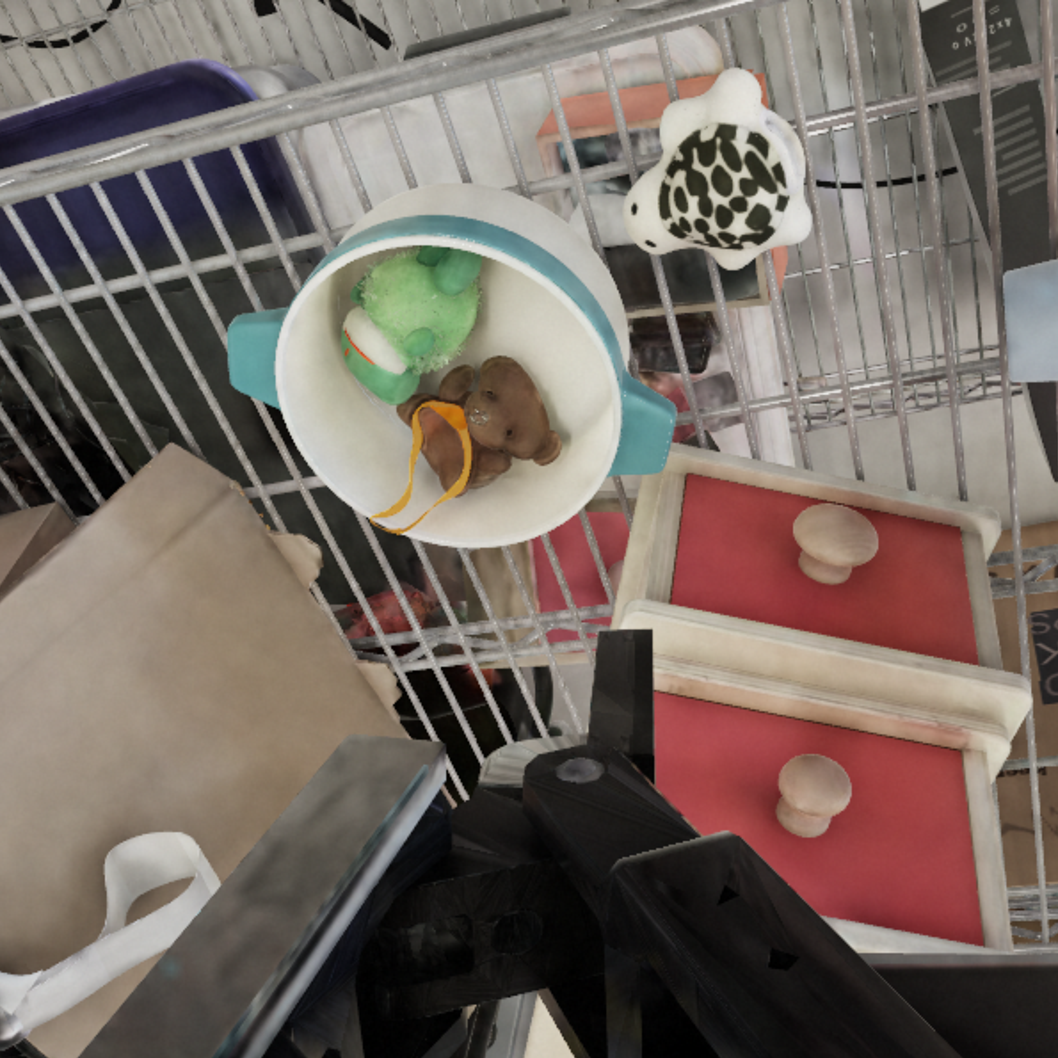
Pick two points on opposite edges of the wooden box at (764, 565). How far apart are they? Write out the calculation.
Physical span ≈ 15.8 cm
Opposite edges: (629, 532), (995, 622)
Apparent span = √((995 - 629)² + (622 - 532)²) = 377 px
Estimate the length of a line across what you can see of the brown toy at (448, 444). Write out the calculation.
Physical span ≈ 4.1 cm
Opposite edges: (424, 393), (469, 488)
Apparent span = √((469 - 424)² + (488 - 393)²) = 105 px
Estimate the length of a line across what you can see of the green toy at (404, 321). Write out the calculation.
Physical span ≈ 4.6 cm
Opposite edges: (352, 309), (465, 336)
Apparent span = √((465 - 352)² + (336 - 309)²) = 116 px
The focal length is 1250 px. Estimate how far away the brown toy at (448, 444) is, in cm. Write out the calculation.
Distance = focal length · physical span / apparent span = 1250 · 4.1 / 105 = 48.8 cm
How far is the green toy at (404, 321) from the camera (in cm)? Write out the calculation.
Distance = focal length · physical span / apparent span = 1250 · 4.6 / 116 = 49.6 cm
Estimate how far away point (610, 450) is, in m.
0.449
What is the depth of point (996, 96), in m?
0.847
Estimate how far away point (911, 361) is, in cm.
112.2
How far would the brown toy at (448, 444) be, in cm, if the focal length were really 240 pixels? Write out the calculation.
Distance = focal length · physical span / apparent span = 240 · 4.1 / 105 = 9.4 cm
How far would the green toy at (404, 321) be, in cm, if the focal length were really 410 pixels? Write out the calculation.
Distance = focal length · physical span / apparent span = 410 · 4.6 / 116 = 16.3 cm
